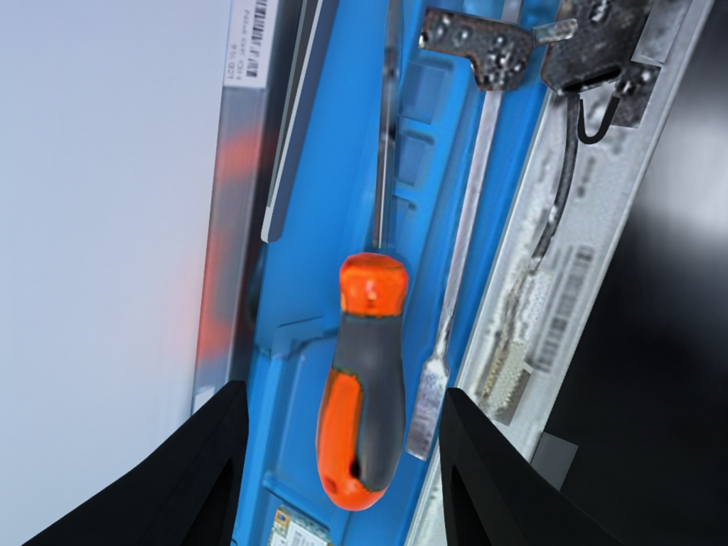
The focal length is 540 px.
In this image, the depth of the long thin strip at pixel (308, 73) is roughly one hundred fifty-one millimetres.
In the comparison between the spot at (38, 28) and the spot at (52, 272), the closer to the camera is the spot at (38, 28).
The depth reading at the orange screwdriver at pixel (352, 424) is one hundred fifty-one millimetres.
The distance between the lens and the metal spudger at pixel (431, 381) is one hundred sixty millimetres.
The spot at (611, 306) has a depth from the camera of one hundred thirty-two millimetres.
